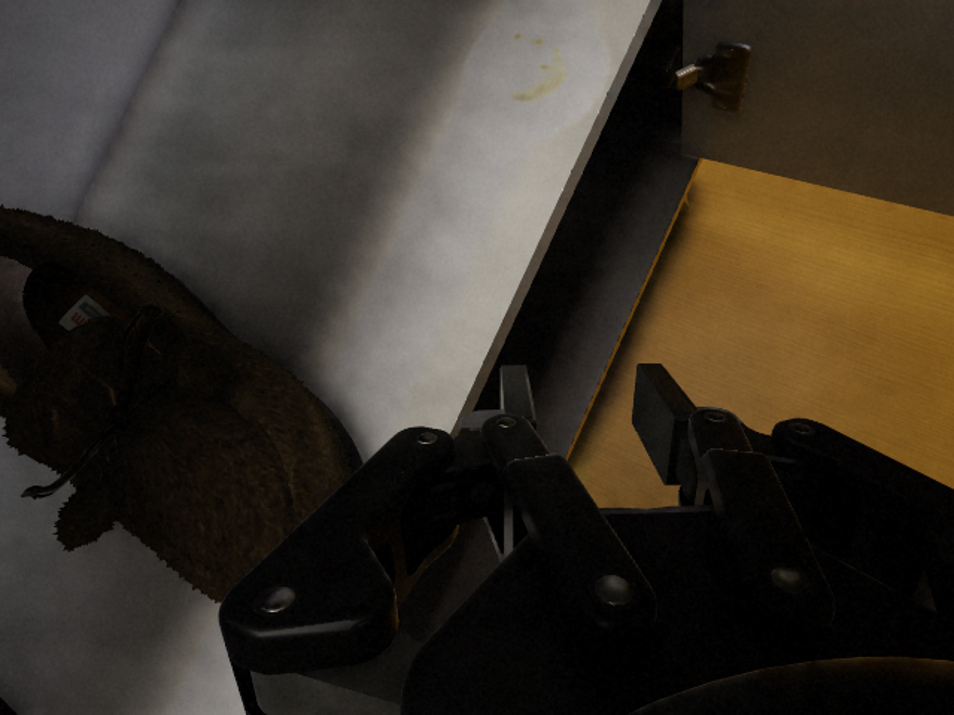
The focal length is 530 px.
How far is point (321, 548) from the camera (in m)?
0.087
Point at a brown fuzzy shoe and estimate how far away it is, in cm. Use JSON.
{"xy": [137, 385], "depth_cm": 20.1}
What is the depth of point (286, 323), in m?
0.277
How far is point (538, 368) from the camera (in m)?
0.448
